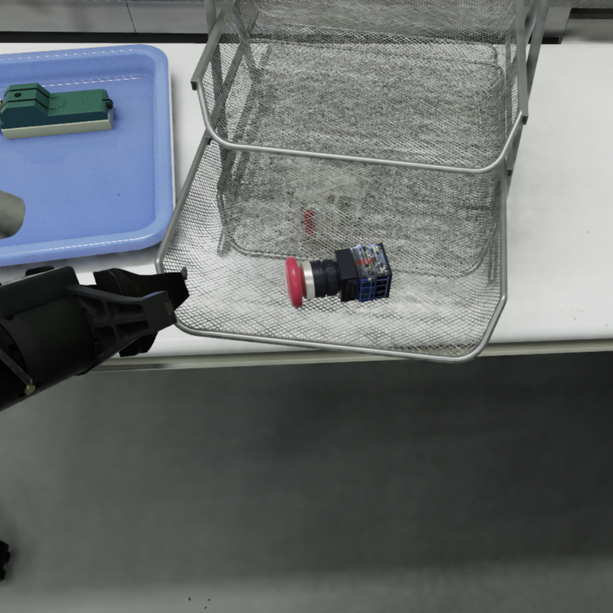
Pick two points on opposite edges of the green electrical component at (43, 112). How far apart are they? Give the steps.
True size ≈ 5.5 cm
Edges: (41, 86), (46, 136)
Size in the image = √((46 - 41)² + (136 - 86)²) = 50 px
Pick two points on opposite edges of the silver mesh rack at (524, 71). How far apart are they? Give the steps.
True size ≈ 27.6 cm
Edges: (199, 143), (509, 187)
Size in the image = √((509 - 199)² + (187 - 143)²) = 313 px
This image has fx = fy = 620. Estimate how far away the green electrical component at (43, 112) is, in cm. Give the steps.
Distance from the camera = focal length × true size / size in the image = 620 × 5.5 / 50 = 68.2 cm
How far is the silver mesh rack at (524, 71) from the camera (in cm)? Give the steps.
Distance from the camera = focal length × true size / size in the image = 620 × 27.6 / 313 = 54.7 cm
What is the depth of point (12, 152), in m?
0.71
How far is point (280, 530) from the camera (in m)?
1.26
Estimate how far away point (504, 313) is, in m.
0.63
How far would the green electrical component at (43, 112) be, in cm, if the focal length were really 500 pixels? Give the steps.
Distance from the camera = focal length × true size / size in the image = 500 × 5.5 / 50 = 55.0 cm
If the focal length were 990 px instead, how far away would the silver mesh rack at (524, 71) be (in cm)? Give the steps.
Distance from the camera = focal length × true size / size in the image = 990 × 27.6 / 313 = 87.3 cm
